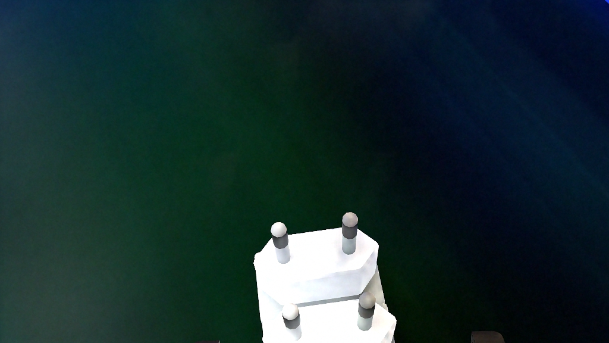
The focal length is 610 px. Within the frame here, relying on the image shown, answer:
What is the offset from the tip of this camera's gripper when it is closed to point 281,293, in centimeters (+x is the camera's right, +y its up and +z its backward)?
(-1.8, 2.0, -0.2)

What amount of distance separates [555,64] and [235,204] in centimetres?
16.4

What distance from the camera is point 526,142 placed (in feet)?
0.869

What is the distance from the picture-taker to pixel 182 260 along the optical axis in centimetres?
24.2

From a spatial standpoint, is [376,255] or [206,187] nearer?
[376,255]

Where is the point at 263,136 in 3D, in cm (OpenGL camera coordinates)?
(-1.9, 1.6, -27.3)

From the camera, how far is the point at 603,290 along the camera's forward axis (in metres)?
0.228

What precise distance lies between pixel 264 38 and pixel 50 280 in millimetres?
150

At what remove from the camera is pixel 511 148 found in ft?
0.865

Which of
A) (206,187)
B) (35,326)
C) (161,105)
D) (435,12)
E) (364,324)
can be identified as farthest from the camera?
(435,12)

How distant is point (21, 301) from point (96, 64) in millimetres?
122

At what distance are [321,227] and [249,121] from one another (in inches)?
2.50

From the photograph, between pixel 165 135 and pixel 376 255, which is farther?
pixel 165 135

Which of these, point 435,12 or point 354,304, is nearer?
point 354,304

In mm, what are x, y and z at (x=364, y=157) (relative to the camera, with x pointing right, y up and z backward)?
(26, 6, -264)

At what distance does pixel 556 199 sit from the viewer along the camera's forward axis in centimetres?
25.0

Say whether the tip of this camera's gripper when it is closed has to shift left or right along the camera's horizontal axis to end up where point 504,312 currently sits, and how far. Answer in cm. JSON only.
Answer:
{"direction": "right", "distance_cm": 6.2}

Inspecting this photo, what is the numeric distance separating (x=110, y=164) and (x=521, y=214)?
0.176m

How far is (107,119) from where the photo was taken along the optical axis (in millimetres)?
282

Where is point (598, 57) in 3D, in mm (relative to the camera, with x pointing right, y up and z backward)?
(139, 54, -289)

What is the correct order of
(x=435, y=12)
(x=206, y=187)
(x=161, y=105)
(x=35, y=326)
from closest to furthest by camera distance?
(x=35, y=326) → (x=206, y=187) → (x=161, y=105) → (x=435, y=12)

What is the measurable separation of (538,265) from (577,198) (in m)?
0.036

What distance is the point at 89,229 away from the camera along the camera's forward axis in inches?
9.90

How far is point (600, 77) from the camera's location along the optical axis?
11.11 inches

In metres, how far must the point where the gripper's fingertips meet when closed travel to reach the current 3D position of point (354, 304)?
0.021

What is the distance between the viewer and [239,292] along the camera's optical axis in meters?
0.234
